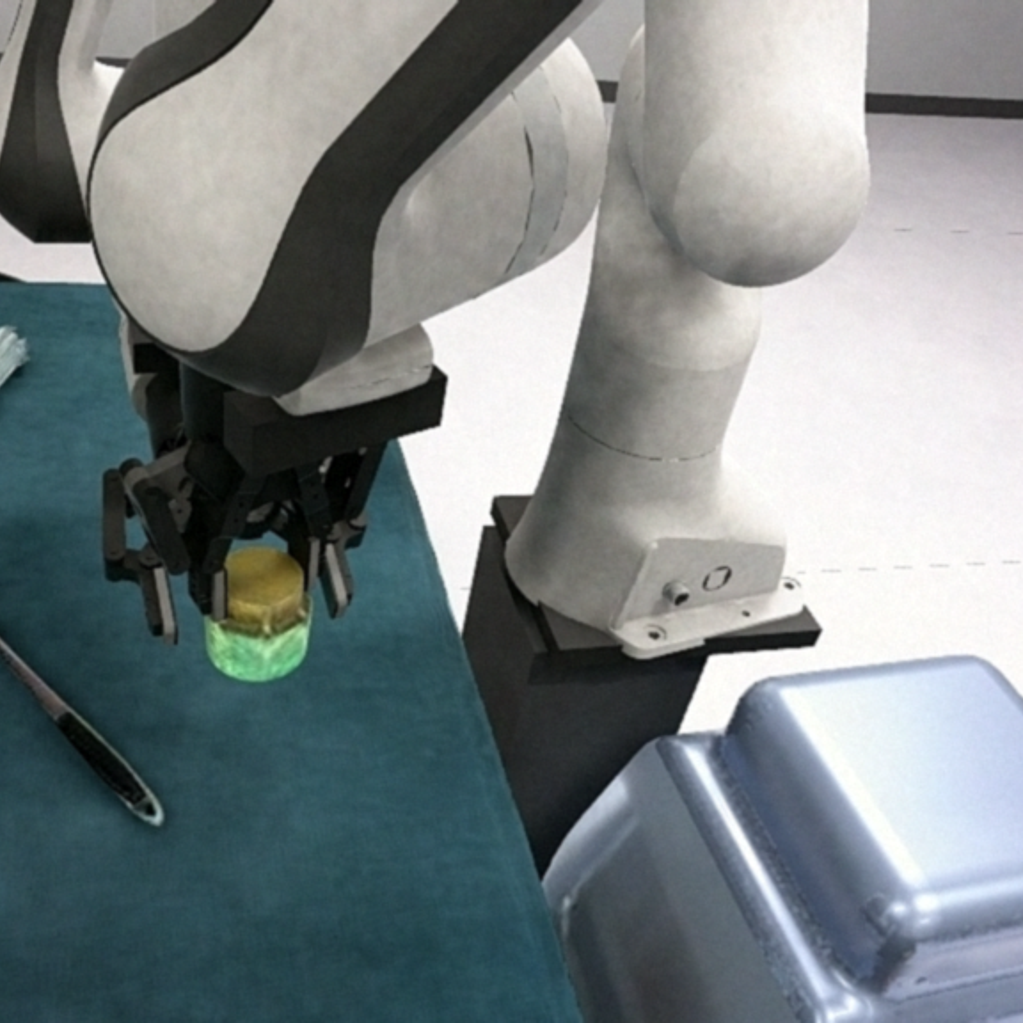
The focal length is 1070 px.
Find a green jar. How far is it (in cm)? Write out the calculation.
Pixel: (238, 643)
Endpoints: (207, 654), (308, 631)
Size in pixels = sqrt((308 - 207)**2 + (654 - 631)**2) = 104 px
Real size ~ 5.8 cm
Depth = focal length * real size / size in pixels = 1070 * 5.8 / 104 = 59.7 cm
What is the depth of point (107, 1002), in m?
0.522
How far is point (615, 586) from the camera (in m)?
0.727
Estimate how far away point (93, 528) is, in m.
0.793
